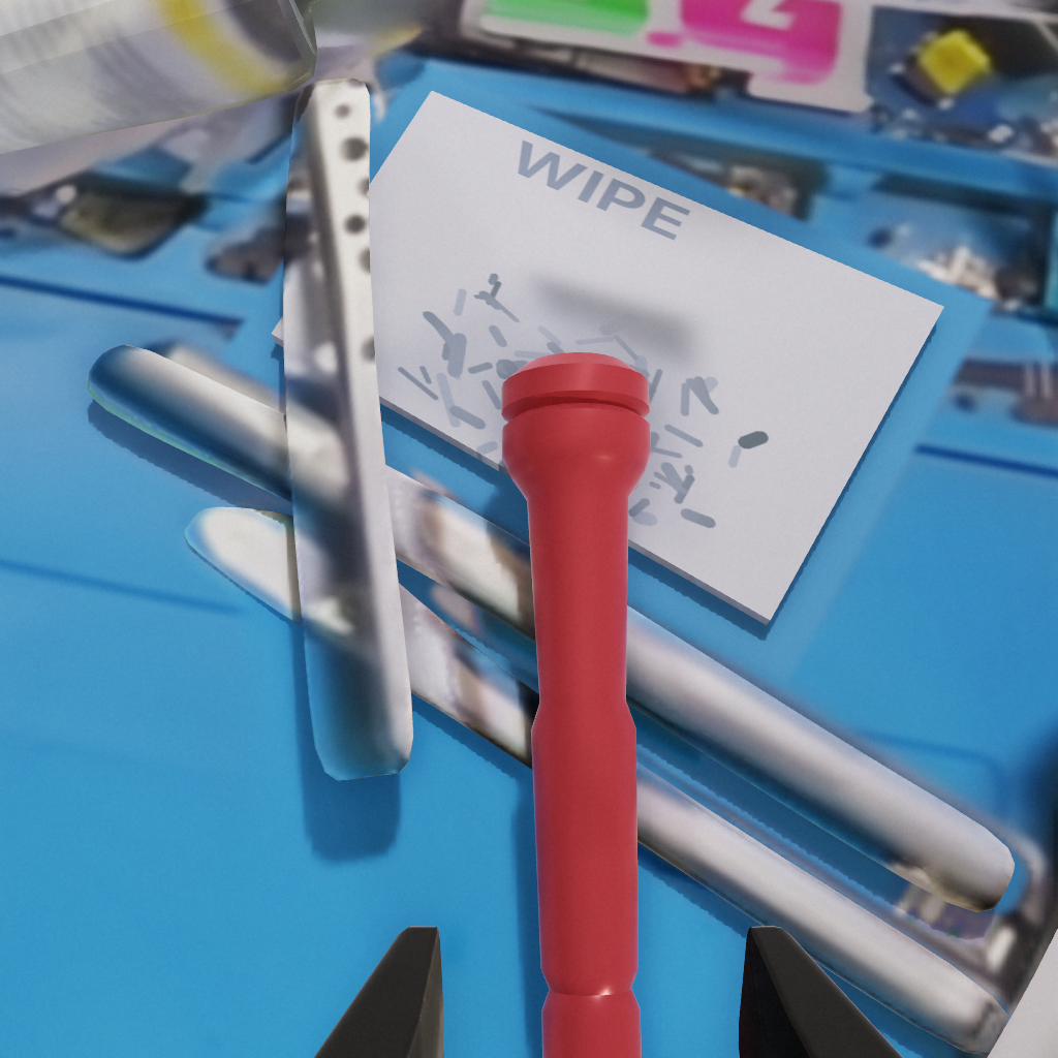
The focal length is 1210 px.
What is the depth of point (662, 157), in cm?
16.2
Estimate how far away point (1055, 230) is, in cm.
15.8
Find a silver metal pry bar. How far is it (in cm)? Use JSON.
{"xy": [848, 808], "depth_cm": 13.0}
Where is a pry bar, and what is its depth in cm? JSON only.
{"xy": [744, 867], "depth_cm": 13.0}
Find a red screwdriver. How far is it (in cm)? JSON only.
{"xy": [583, 858], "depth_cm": 12.0}
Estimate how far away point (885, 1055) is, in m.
0.081
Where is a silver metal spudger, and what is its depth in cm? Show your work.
Position in the image: (334, 282)
Edges: (287, 433), (382, 426)
Span in the image = √((382 − 287)² + (433 − 426)²) = 95 px
Actual span ≈ 1.1 cm
Distance = focal length × actual span / span in the image = 1210 × 1.1 / 95 = 14.0 cm
